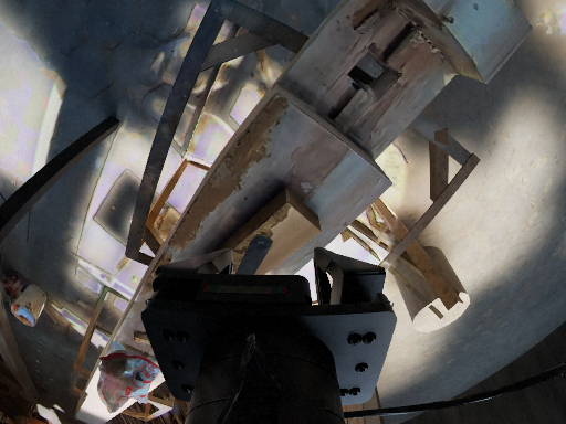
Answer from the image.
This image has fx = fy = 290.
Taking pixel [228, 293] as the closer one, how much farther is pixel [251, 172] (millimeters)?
212
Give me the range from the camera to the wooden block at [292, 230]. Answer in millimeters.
332
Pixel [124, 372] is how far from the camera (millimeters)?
516
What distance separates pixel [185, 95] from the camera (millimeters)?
396
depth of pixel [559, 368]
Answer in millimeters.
81
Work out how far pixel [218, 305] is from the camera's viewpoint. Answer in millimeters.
107
